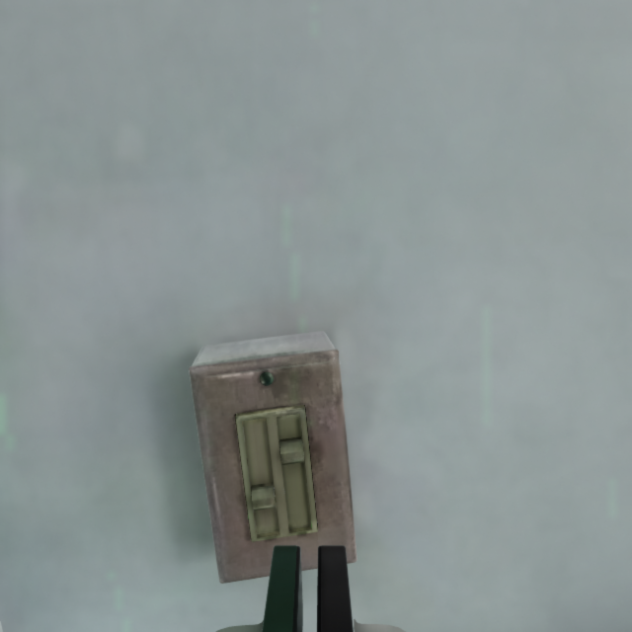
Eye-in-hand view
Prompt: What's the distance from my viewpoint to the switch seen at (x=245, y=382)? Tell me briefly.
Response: The camera is 22.5 cm from the switch seen at (x=245, y=382).

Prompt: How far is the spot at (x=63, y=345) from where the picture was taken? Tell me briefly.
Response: I'd estimate 25.9 cm.

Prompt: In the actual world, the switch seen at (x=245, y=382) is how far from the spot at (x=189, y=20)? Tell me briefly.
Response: About 18.2 cm.

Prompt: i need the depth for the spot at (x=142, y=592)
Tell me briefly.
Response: Maybe 28.7 cm.

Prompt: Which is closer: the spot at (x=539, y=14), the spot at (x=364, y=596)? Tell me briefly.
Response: The spot at (x=539, y=14) is the nearer one.

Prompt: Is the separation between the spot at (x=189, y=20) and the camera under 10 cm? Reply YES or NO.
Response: NO

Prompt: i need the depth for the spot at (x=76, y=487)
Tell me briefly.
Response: Roughly 27.2 cm.

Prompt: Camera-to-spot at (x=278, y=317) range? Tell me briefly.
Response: 27.1 cm, roughly.

